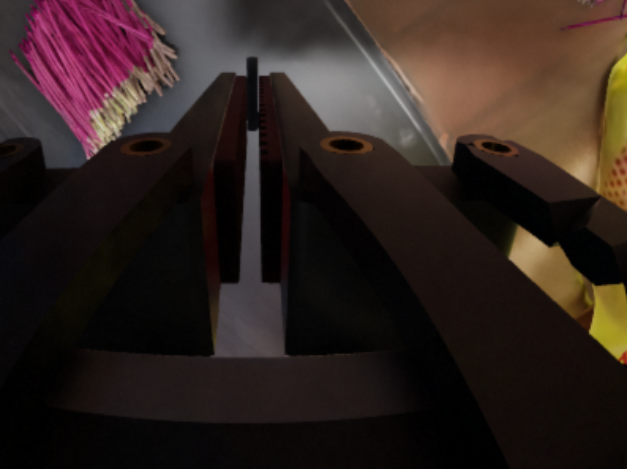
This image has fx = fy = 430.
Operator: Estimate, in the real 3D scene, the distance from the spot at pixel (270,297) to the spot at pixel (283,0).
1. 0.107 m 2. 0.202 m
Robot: 2. 0.202 m
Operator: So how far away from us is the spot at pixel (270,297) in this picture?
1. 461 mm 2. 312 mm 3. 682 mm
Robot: 2. 312 mm
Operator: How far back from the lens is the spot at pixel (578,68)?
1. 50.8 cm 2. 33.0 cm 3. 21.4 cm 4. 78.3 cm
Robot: 3. 21.4 cm
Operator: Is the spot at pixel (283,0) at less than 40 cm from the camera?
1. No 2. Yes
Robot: 2. Yes
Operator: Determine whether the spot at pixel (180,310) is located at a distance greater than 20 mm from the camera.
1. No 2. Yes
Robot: 2. Yes
